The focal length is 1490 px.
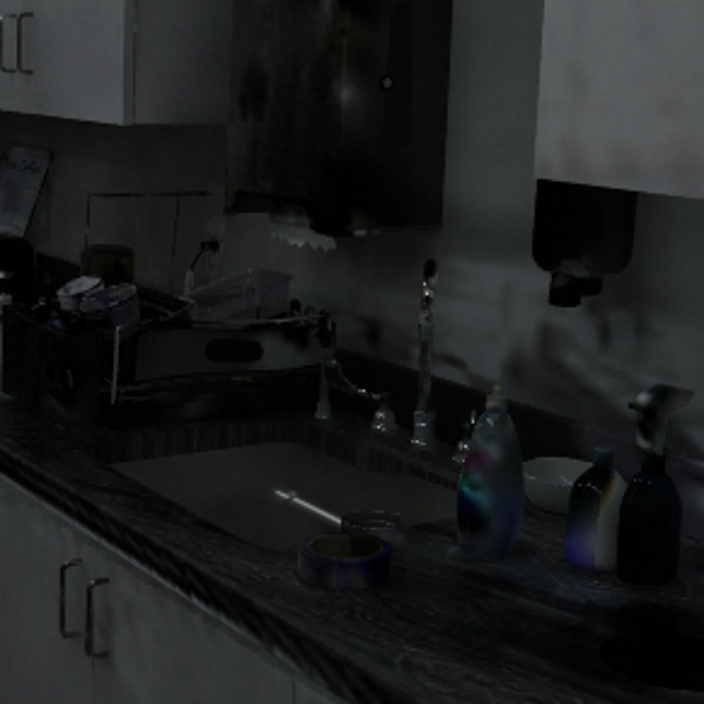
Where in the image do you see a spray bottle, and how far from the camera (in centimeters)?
[651, 550], 170.3 centimeters

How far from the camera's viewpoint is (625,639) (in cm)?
157.3

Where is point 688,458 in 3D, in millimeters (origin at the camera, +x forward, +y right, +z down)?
(1893, 417, 132)

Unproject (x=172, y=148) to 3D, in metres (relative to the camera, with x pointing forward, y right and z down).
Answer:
(2.919, -0.354, -0.402)

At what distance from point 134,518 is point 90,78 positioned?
0.91 meters

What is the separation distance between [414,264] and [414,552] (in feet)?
2.17

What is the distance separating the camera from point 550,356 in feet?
6.90

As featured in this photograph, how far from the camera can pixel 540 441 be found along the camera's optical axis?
2.10 meters

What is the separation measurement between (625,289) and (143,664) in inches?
30.90

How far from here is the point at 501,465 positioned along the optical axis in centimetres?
175.7

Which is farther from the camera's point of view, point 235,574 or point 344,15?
point 344,15

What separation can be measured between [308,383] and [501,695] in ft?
3.54

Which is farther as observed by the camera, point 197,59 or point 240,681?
point 197,59

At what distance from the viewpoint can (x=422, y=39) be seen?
7.160 feet

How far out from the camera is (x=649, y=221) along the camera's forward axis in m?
1.93

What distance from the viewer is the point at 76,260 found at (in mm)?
3315

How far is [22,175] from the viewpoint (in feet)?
11.30
